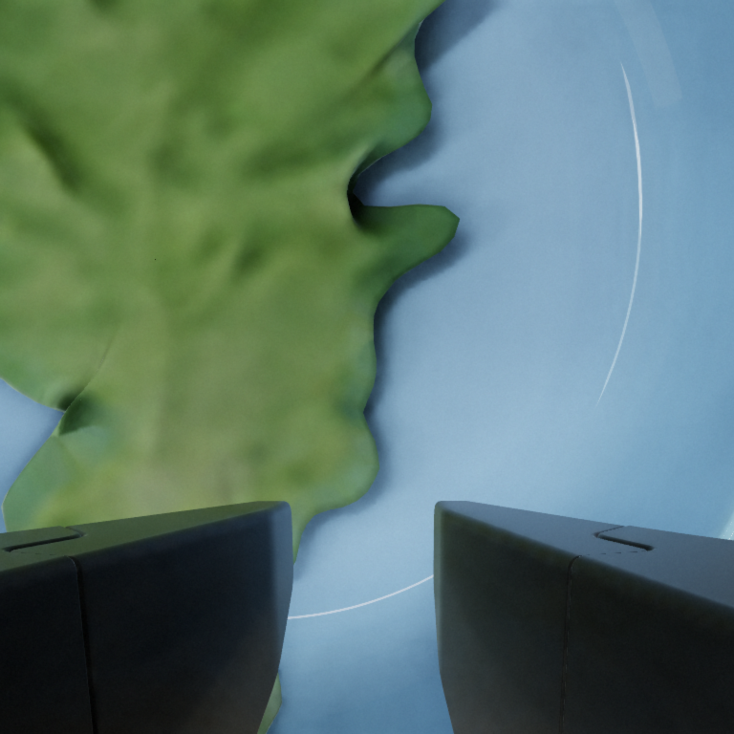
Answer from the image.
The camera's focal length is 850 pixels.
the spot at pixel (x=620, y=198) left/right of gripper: Right
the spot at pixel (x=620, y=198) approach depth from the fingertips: 5.8 centimetres
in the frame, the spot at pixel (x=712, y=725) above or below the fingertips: Below
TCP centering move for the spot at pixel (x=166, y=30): 3.5 centimetres left / 6.3 centimetres up
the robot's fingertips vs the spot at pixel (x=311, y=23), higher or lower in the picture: Lower
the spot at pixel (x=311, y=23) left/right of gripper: Left
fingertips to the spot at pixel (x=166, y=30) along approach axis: 6.4 centimetres
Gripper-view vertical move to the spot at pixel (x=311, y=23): Up
